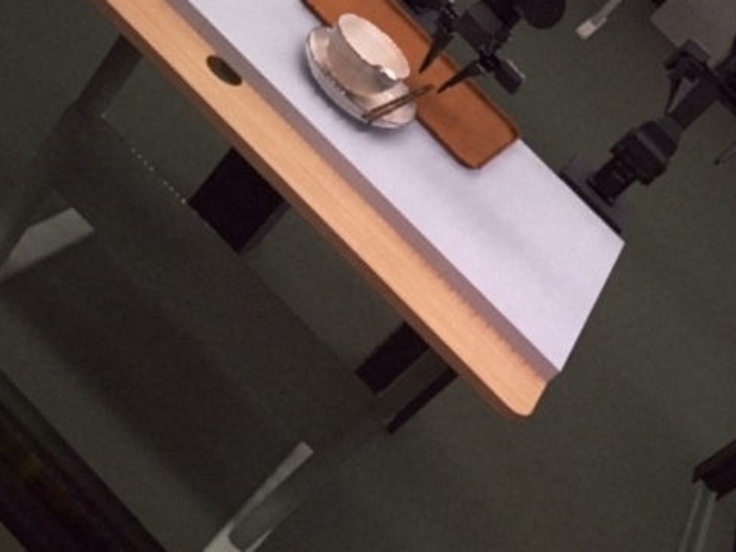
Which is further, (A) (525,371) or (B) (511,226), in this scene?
(B) (511,226)

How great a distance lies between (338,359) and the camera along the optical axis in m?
1.447

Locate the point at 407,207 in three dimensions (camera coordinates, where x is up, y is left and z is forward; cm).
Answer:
(8.4, -4.8, 131.1)

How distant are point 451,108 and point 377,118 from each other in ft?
0.992

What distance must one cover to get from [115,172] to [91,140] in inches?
2.19

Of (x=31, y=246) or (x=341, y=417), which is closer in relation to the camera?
(x=341, y=417)

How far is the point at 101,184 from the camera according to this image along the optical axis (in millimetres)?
1495

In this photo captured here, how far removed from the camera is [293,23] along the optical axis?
57.12 inches

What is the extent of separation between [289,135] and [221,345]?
0.367 m

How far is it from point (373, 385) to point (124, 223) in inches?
27.79

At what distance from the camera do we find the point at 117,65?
4.588 ft

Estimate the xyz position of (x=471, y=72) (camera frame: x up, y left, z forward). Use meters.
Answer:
(0.279, -0.142, 1.455)

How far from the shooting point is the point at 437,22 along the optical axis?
1.445m

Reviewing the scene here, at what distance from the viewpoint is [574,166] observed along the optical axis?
1808mm

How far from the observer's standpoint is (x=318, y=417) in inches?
58.78

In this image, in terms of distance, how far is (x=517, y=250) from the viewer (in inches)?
56.50

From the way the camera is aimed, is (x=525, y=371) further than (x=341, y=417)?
No
